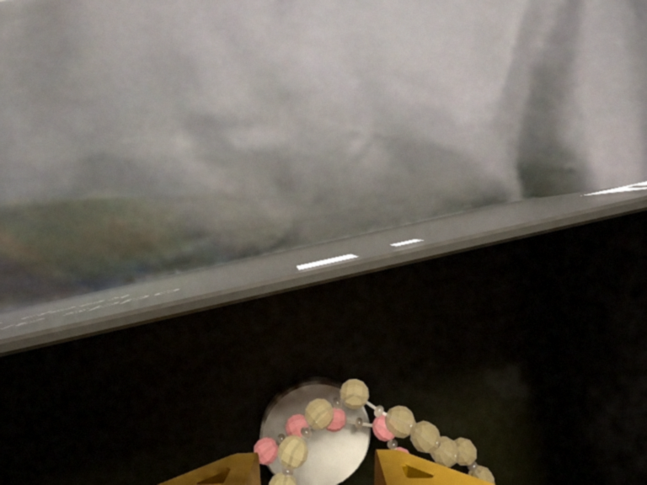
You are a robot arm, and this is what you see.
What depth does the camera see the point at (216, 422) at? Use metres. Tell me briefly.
Close to 0.121 m.
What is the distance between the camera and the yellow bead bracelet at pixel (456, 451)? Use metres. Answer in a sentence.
It's 0.113 m away.
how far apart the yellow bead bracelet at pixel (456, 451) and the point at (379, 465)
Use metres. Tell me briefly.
approx 0.046 m
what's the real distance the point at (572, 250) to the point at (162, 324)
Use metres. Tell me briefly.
Just about 0.114 m.
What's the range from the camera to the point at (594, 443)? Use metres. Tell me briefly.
Maybe 0.120 m.
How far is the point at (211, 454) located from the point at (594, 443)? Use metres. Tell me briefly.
Close to 0.110 m.
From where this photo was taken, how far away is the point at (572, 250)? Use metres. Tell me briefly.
Looks like 0.112 m.
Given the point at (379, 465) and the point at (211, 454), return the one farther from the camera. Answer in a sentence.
The point at (211, 454) sits farther back.
